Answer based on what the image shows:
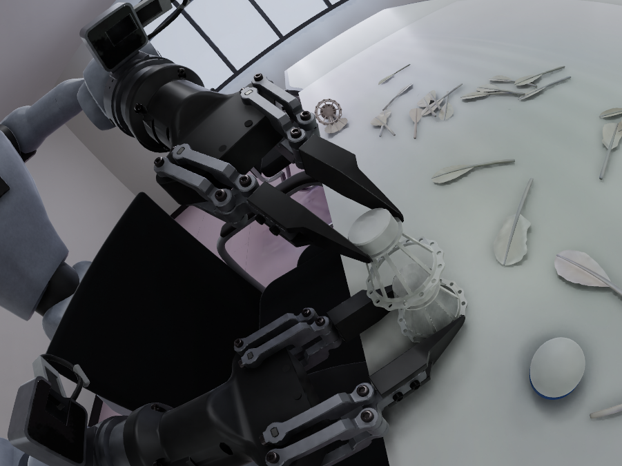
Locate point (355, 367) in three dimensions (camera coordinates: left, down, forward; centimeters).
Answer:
(-4.4, 13.4, 27.2)

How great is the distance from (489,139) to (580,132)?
0.272 feet

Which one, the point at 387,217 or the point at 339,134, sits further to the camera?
the point at 339,134

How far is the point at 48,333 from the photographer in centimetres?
39.2

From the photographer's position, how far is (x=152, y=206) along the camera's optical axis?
1.911 feet

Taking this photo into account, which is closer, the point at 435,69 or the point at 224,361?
the point at 435,69

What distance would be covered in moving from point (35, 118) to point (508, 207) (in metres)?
0.80

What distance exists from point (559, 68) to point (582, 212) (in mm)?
208

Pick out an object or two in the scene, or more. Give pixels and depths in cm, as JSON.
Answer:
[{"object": "white feather", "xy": [512, 228], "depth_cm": 15.3}]

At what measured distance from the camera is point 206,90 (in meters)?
0.17

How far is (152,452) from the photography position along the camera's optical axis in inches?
4.49

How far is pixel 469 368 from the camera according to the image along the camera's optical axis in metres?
0.12

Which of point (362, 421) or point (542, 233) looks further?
point (542, 233)

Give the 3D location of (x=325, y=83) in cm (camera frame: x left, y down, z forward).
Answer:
(-3.5, -38.3, 69.7)

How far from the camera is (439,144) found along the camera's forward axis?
0.26 meters

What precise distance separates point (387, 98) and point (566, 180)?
30.7 centimetres

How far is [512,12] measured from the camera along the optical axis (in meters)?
0.37

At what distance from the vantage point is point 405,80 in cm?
40.9
